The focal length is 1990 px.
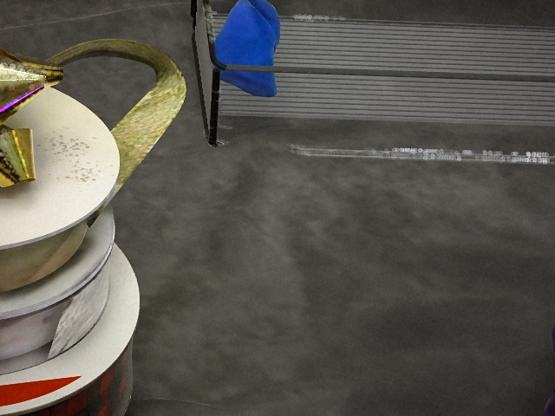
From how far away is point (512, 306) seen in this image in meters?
0.617

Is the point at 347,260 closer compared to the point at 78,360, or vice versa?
the point at 78,360

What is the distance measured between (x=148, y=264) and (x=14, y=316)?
0.440 ft

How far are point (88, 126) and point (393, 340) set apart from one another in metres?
0.128

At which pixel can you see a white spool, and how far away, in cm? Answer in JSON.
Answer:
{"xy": [45, 332], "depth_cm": 50.1}

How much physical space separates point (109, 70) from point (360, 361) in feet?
0.564

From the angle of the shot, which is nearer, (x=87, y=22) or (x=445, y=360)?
(x=445, y=360)

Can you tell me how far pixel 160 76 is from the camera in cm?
57.1

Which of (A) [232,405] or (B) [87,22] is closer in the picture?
(A) [232,405]

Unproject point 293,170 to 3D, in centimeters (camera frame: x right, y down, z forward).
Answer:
(0.5, -1.3, 66.3)

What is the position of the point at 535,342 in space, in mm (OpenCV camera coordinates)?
(78, 41, 604)

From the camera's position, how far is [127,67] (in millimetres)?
706

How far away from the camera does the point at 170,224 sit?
24.82 inches

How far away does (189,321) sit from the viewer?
23.29 inches

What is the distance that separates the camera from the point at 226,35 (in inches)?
27.13

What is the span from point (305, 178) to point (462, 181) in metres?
0.054

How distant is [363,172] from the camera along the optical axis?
0.668m

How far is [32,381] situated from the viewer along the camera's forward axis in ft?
1.616
